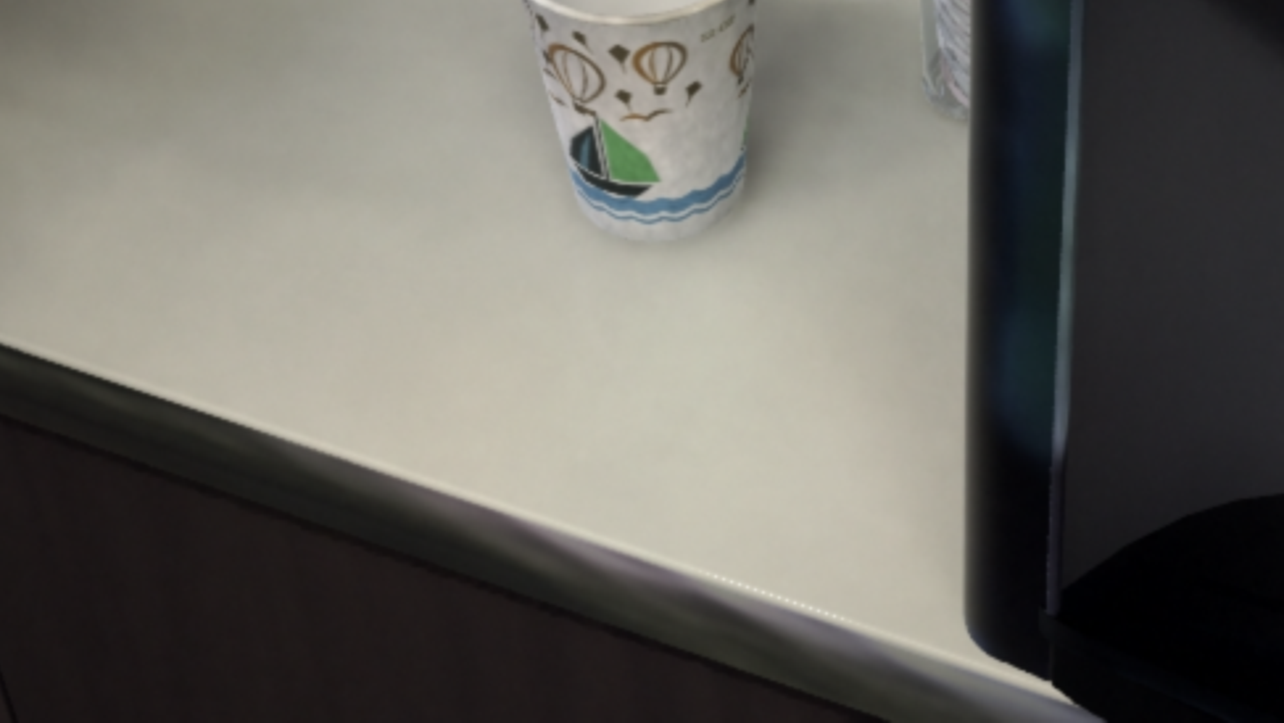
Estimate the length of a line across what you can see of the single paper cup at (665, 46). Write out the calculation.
True size ~ 7.5 cm
Endpoints: (530, 31), (753, 57)
Apparent size = sqrt((753 - 530)**2 + (57 - 31)**2) = 225 px
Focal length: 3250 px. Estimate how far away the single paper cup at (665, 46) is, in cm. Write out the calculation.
Distance = focal length * true size / apparent size = 3250 * 7.5 / 225 = 108.3 cm
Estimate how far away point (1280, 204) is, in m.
0.887
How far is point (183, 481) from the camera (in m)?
1.144
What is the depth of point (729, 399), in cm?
106.7
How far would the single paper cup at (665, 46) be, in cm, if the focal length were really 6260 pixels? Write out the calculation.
Distance = focal length * true size / apparent size = 6260 * 7.5 / 225 = 208.7 cm
